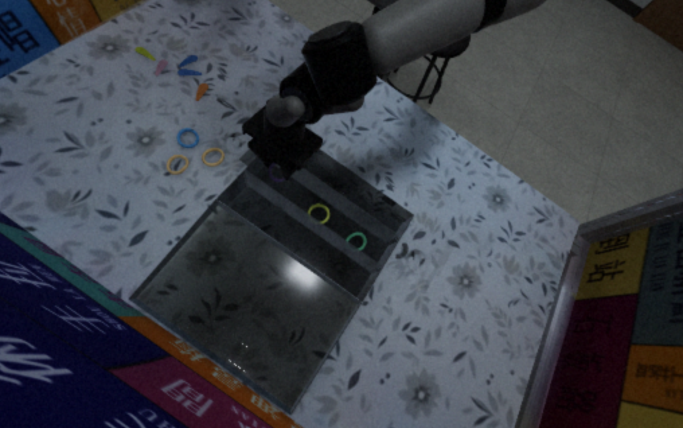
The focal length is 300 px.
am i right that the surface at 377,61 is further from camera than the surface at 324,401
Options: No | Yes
No
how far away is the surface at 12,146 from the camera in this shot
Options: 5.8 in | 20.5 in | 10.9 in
20.5 in
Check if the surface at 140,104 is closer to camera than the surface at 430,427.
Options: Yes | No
No
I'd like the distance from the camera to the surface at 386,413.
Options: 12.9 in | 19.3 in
19.3 in
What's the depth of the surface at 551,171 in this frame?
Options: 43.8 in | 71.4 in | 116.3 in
71.4 in
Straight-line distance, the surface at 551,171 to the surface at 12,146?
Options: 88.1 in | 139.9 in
88.1 in
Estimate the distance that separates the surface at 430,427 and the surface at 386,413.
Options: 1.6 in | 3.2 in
3.2 in
